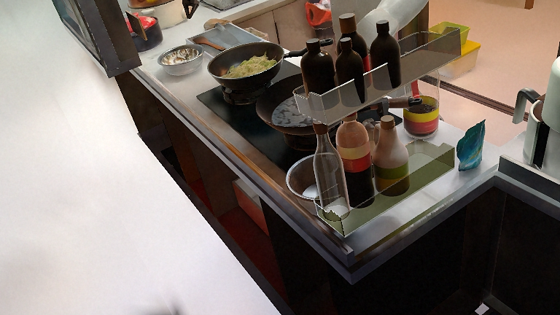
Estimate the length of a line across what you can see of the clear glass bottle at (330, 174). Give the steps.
Real size ≈ 6.4 cm
Edges: (315, 177), (344, 172)
Size in the image = √((344 - 315)² + (177 - 172)²) = 29 px
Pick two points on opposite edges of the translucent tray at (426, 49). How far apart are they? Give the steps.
Real size ≈ 37.4 cm
Edges: (299, 112), (460, 37)
Size in the image = √((460 - 299)² + (112 - 37)²) = 178 px
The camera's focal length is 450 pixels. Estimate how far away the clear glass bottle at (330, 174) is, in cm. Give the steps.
Distance from the camera = focal length × real size / size in the image = 450 × 6.4 / 29 = 99.3 cm
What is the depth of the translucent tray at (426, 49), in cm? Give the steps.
Distance from the camera = focal length × real size / size in the image = 450 × 37.4 / 178 = 94.6 cm
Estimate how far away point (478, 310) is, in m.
1.789
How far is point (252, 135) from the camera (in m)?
1.585
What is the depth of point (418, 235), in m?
1.149
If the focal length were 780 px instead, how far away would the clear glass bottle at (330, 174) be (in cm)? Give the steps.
Distance from the camera = focal length × real size / size in the image = 780 × 6.4 / 29 = 172.1 cm
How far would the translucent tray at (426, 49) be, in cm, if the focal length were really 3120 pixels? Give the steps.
Distance from the camera = focal length × real size / size in the image = 3120 × 37.4 / 178 = 655.6 cm
